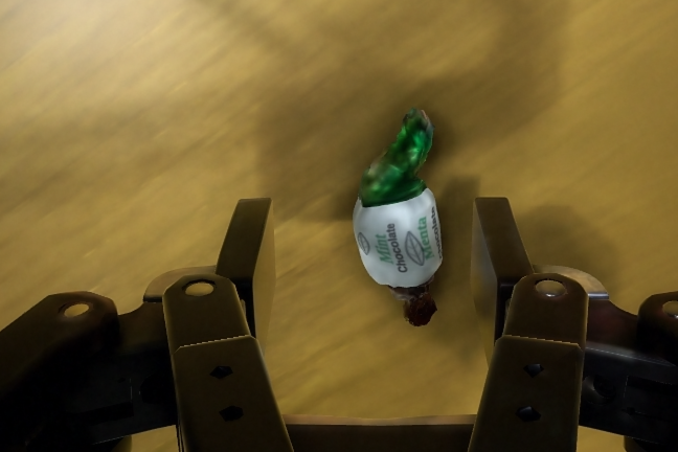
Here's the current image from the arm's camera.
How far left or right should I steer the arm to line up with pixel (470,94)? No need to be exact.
right by 2 cm
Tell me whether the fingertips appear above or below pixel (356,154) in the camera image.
below
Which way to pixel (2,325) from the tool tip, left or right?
left
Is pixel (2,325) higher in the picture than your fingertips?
no
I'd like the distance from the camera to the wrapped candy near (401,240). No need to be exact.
20 cm
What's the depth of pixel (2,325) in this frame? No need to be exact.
23 cm
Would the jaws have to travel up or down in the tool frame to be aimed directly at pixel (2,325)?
down
